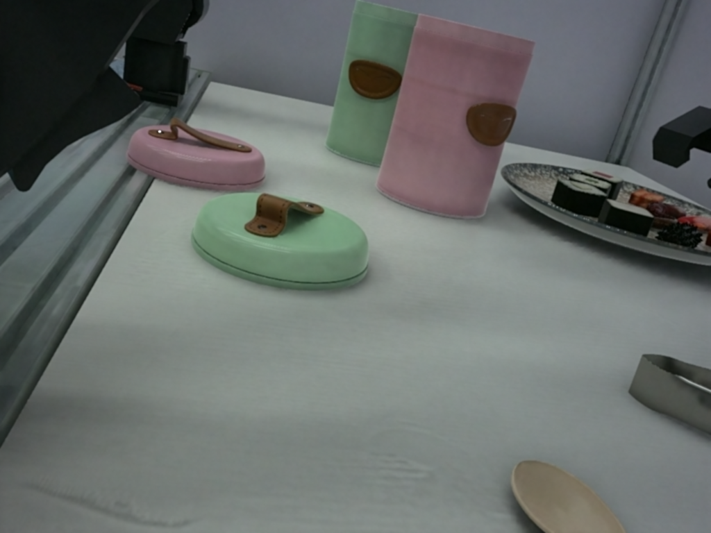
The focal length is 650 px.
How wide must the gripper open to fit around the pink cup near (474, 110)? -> Best guess: 4.0 in.
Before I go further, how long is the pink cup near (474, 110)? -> 6.2 in or so.
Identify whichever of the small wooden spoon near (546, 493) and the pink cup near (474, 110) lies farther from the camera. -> That's the pink cup.
